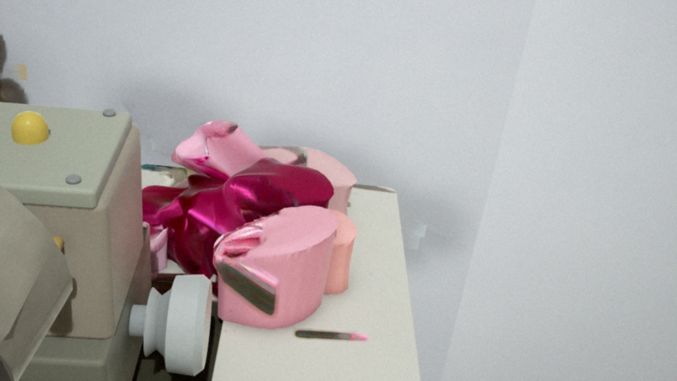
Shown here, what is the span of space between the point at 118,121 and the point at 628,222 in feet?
2.435

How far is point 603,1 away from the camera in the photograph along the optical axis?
85.4 cm

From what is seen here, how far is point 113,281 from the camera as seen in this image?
481 millimetres

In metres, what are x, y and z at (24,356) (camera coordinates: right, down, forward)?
(-0.048, 0.025, 0.113)

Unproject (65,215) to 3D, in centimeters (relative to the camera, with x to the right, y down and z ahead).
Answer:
(-16.2, 1.5, 44.4)

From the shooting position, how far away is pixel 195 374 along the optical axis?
55.2 cm

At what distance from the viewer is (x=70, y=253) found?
458 millimetres

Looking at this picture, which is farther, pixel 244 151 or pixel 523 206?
pixel 523 206

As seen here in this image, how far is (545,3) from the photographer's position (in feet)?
2.802

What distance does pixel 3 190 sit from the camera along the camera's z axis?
0.345ft

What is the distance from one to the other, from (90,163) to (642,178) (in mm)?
753

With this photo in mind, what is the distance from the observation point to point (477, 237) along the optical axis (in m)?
1.020

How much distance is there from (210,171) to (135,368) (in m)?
0.222

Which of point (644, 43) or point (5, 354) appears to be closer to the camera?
point (5, 354)

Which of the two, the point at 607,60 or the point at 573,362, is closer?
the point at 607,60

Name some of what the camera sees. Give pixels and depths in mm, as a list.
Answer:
- sewing machine handwheel (184, 306): 534 mm
- rolled pink cloth (264, 287): 634 mm

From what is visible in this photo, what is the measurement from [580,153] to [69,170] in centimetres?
69.2

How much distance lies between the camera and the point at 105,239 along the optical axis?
457 mm
